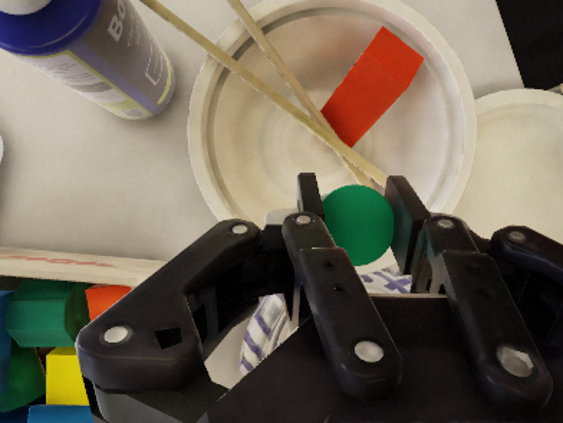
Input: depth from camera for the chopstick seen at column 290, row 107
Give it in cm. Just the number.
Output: 24.2
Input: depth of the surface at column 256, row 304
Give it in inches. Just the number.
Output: 5.0
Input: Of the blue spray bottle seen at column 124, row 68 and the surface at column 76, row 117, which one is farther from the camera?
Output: surface at column 76, row 117
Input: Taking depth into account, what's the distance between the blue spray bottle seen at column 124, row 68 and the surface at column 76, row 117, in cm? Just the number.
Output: 10.7
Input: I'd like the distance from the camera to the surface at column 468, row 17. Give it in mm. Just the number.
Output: 296
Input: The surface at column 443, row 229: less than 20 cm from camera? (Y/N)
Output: Y
